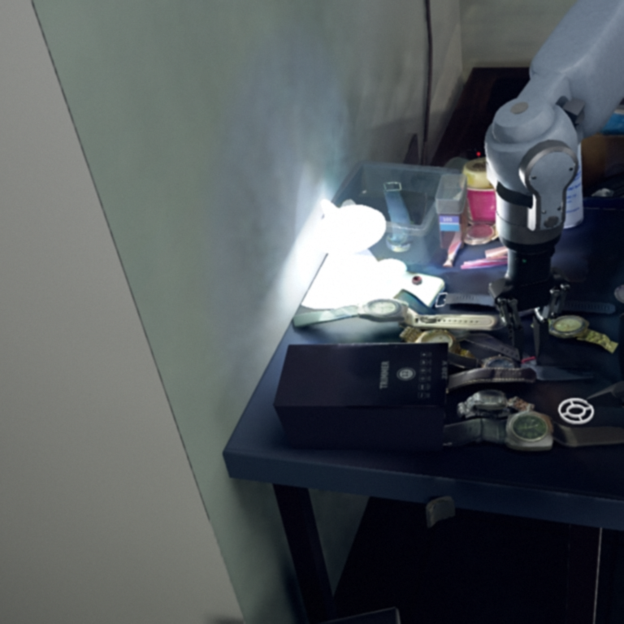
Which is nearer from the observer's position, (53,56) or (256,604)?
(53,56)

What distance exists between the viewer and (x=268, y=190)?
1179 millimetres

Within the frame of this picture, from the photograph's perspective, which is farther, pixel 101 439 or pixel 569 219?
pixel 569 219

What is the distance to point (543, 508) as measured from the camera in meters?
1.016

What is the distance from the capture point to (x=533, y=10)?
6.738ft

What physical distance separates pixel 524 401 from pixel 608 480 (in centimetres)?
14.3

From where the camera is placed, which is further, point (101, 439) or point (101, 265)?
point (101, 439)

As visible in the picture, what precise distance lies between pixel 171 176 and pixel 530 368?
19.26 inches

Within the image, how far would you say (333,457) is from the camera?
1.082 metres

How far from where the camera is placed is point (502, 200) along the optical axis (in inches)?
38.91

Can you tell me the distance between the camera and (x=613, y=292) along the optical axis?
4.063ft

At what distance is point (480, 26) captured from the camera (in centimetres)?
211.7

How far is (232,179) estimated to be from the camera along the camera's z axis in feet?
3.536

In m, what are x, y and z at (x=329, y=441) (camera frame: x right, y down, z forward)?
(0.021, 0.153, 1.079)

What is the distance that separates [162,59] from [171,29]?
0.119 ft

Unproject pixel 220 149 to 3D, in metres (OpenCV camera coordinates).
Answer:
(-0.104, -0.185, 1.041)

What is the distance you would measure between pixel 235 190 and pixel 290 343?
26.1 cm
